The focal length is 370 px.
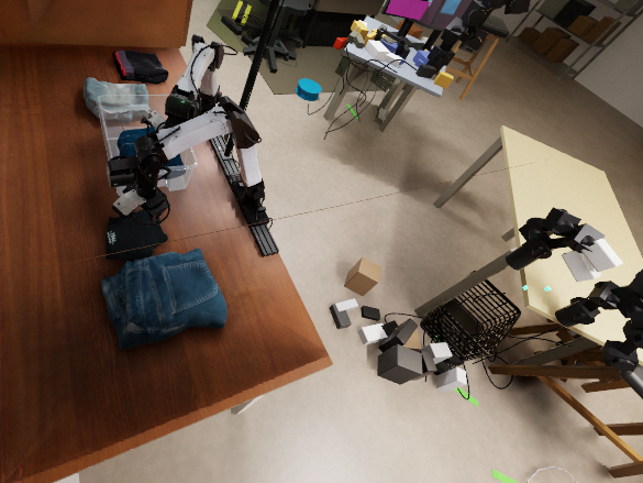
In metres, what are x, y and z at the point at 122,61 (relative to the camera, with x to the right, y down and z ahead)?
(-0.896, -0.813, 1.400)

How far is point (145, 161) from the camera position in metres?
0.797

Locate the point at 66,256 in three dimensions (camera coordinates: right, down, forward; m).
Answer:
(-0.731, 0.041, 0.924)

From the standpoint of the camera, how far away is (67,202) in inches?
39.44

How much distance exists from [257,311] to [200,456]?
794 mm

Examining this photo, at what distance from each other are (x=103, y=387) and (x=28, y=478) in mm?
200

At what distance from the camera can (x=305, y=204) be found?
2464mm

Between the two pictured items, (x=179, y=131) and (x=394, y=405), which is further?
(x=394, y=405)

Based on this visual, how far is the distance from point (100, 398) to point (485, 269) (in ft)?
5.519

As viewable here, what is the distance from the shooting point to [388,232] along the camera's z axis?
8.642 ft

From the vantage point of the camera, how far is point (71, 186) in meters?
1.035

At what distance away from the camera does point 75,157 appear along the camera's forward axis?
3.583ft

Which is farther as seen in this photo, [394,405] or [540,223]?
[394,405]

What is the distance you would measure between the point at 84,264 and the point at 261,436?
1.078 metres

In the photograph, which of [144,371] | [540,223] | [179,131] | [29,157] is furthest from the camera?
[540,223]

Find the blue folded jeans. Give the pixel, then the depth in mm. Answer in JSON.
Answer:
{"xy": [135, 308], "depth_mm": 893}

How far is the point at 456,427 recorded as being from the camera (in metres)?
2.062

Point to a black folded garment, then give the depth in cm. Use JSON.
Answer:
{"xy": [147, 66], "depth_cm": 145.0}

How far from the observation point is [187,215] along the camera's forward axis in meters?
1.168
